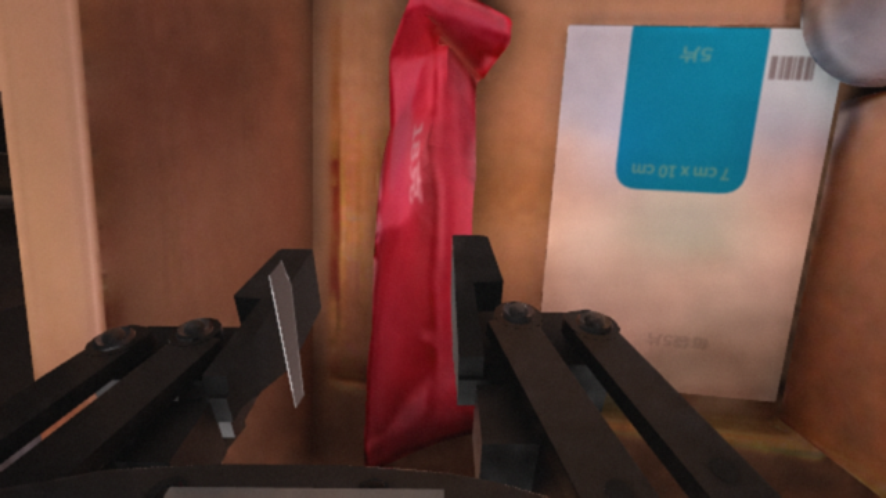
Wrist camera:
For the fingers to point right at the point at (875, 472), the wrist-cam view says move down.
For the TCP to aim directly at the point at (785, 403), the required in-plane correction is six inches to the right and three inches down.
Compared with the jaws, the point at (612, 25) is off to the right.
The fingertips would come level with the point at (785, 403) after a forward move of two inches.
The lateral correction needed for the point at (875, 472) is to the right.
